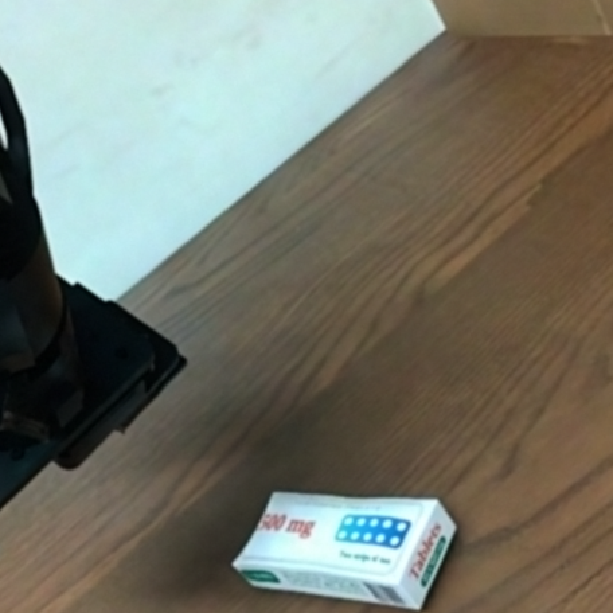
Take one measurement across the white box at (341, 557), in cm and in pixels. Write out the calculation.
True size ≈ 5.1 cm
Edge pixels: (336, 596), (350, 498)
Size in pixels = √((350 − 336)² + (596 − 498)²) = 99 px
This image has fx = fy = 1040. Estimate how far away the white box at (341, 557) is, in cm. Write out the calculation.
Distance from the camera = focal length × true size ÷ size in pixels = 1040 × 5.1 ÷ 99 = 53.6 cm
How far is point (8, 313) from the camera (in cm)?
31.5
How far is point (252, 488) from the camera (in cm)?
66.8
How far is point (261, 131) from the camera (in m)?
1.012
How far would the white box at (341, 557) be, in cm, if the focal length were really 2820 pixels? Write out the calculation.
Distance from the camera = focal length × true size ÷ size in pixels = 2820 × 5.1 ÷ 99 = 145.3 cm
